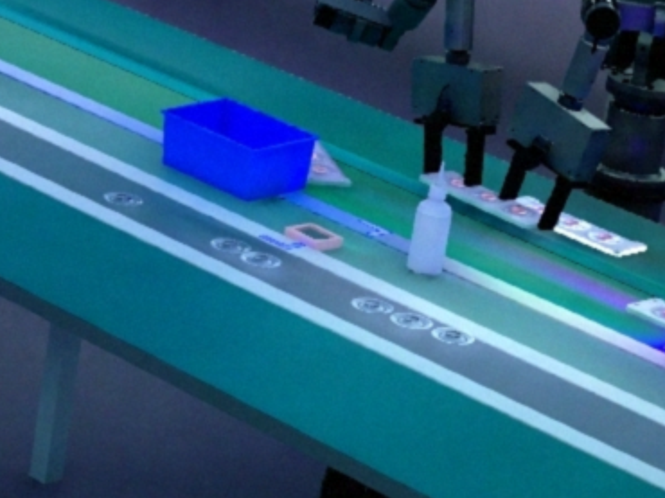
Please estimate how far the blue bin located at [241, 144] lies from the green conveyor belt located at [567, 290]. Give it in m. Roughly is fine. 0.5
depth from camera for pixel [344, 243]
Give it in m. Roughly is fine. 3.9
The green conveyor belt located at [567, 290] or pixel [642, 139], farther from camera? pixel [642, 139]
What depth would a depth sensor at the camera report for the white squeeze bottle located at [435, 229] in m? Roughly is fine. 3.8
